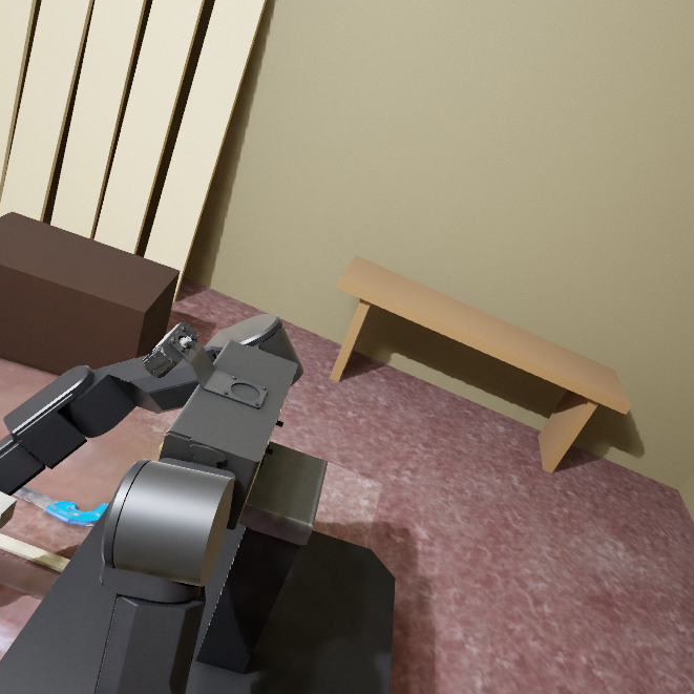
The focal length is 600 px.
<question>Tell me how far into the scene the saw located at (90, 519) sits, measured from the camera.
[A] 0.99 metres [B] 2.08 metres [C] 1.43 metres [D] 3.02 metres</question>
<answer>C</answer>
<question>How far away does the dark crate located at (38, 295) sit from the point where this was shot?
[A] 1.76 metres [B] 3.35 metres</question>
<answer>A</answer>
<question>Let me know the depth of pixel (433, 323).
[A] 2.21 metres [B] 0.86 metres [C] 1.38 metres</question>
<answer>A</answer>
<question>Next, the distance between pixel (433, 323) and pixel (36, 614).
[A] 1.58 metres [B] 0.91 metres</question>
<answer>A</answer>
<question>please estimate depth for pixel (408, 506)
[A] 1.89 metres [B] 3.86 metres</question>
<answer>A</answer>
